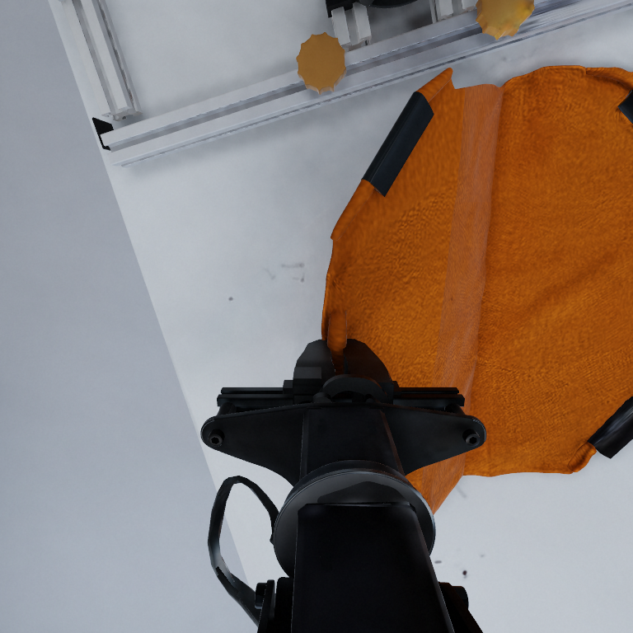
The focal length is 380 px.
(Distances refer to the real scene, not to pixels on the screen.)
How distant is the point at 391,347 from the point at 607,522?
27.8 centimetres

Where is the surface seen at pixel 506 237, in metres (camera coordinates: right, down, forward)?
(0.132, -0.055, 0.264)

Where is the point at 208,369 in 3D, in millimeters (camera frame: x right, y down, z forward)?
(-89, 44, 317)

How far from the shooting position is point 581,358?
28.5cm

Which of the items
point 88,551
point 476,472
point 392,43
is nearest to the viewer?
point 392,43

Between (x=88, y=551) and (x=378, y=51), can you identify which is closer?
(x=378, y=51)

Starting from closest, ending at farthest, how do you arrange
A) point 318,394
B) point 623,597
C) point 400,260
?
point 318,394 < point 400,260 < point 623,597

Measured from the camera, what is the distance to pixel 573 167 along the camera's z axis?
25.0 cm

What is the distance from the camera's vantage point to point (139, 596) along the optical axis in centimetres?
140.3

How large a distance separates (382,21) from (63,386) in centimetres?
132.3

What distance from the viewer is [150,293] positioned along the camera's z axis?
0.994ft

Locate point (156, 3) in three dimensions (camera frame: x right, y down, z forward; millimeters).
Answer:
(-105, -204, 249)

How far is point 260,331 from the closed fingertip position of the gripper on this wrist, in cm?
11.8

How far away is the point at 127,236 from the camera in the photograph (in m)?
1.042

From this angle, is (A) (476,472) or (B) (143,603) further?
(B) (143,603)

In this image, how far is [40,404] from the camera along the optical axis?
3.984 feet

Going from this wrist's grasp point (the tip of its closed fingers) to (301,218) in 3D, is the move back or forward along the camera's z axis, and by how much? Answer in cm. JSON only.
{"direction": "forward", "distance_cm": 7.8}

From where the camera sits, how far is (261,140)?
0.871 ft

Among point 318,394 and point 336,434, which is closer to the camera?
point 336,434

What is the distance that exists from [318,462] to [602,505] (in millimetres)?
341

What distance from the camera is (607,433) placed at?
29.5 centimetres

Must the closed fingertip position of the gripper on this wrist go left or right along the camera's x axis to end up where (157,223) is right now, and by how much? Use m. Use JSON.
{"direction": "left", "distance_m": 0.130}

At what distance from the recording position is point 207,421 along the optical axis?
0.136 m

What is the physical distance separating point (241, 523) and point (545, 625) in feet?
0.984

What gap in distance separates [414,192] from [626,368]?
227 mm

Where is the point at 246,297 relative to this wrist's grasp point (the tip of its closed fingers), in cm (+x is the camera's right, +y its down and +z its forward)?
(-6.5, -3.9, 9.8)

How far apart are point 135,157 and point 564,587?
50.1 centimetres
